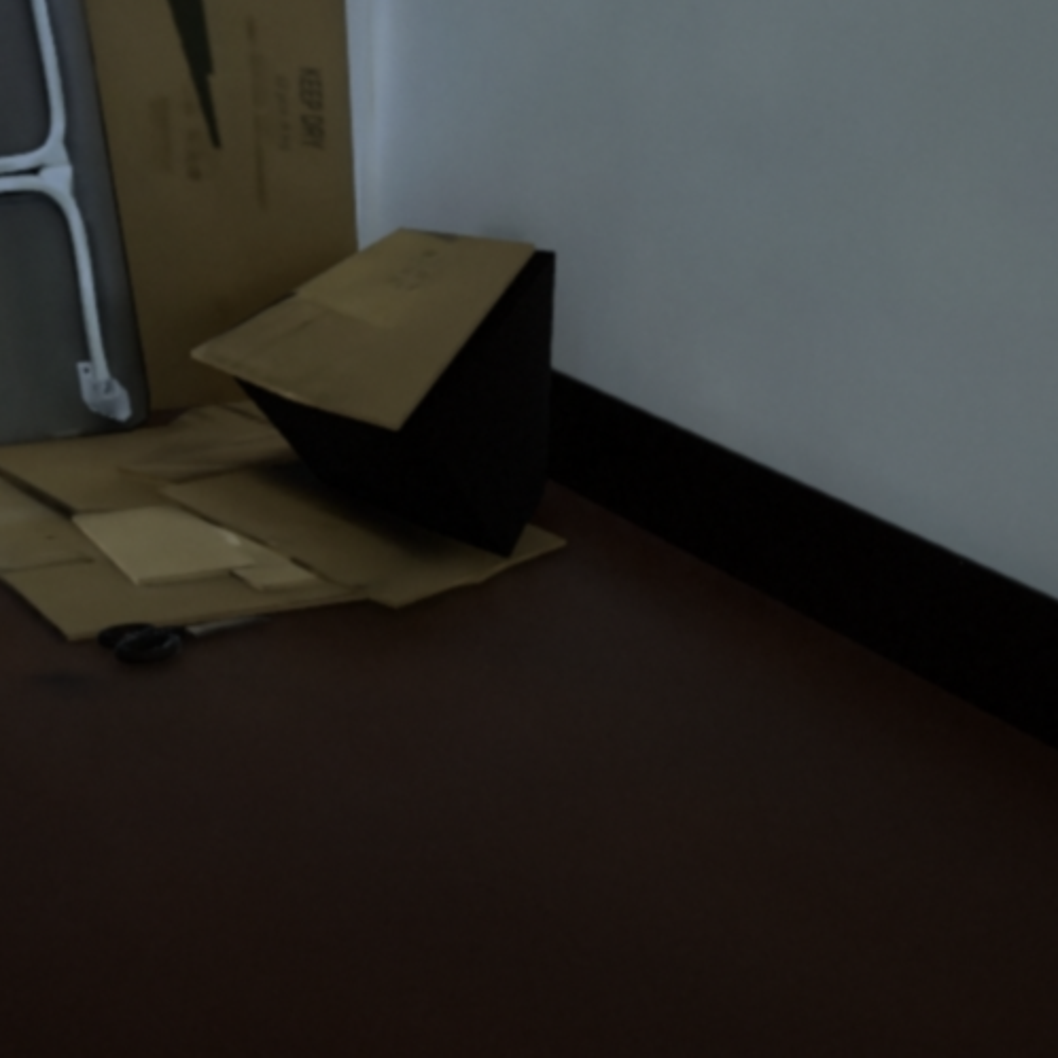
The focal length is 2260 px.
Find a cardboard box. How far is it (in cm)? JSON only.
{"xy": [454, 429], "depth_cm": 221.3}
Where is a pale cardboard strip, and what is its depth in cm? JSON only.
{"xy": [181, 537], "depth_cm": 227.8}
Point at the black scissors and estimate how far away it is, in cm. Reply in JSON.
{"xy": [115, 637], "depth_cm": 201.3}
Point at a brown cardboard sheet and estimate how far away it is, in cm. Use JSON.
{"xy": [272, 509], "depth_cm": 236.4}
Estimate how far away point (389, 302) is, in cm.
237.5
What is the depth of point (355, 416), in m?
2.174
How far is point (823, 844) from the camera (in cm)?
171.1
